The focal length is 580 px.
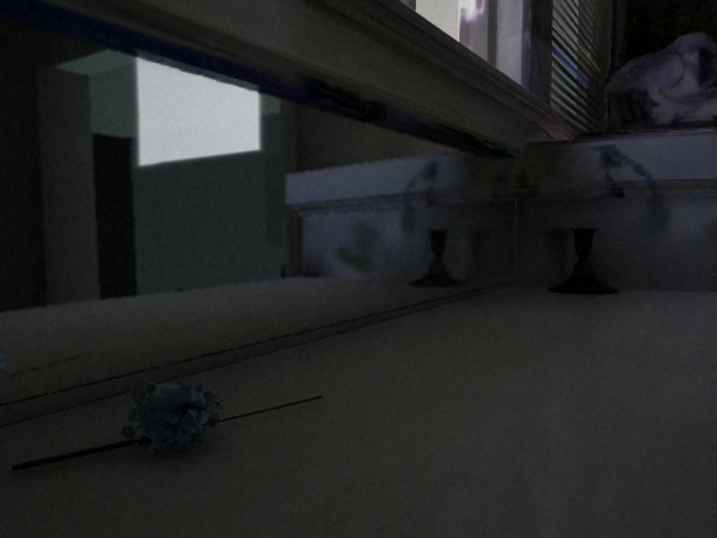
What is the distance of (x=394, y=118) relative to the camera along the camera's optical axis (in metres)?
0.564

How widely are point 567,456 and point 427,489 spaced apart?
64 mm

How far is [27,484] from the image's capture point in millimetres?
208

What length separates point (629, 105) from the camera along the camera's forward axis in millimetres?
1123

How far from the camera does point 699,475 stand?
20.7 centimetres

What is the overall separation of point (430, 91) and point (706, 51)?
0.747 metres

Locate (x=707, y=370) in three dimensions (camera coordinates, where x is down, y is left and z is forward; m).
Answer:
(0.063, -0.216, 0.359)

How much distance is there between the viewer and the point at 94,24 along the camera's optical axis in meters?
0.299

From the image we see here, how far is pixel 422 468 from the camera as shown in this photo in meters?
0.217

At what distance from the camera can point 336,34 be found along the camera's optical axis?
17.90 inches

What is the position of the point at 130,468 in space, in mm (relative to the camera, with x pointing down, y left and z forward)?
(76, 87, 221)

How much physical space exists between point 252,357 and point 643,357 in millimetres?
270

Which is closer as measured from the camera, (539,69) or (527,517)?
(527,517)

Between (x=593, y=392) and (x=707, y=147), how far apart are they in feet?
1.979

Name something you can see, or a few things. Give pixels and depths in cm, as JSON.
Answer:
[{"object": "flower", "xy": [163, 412], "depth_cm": 23.2}, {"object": "bundled cloth", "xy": [685, 88], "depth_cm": 106.0}, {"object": "candlestick", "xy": [581, 266], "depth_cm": 80.7}]

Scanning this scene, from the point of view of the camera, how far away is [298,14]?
1.362 ft

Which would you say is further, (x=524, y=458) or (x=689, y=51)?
(x=689, y=51)

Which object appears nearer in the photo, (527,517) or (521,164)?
(527,517)
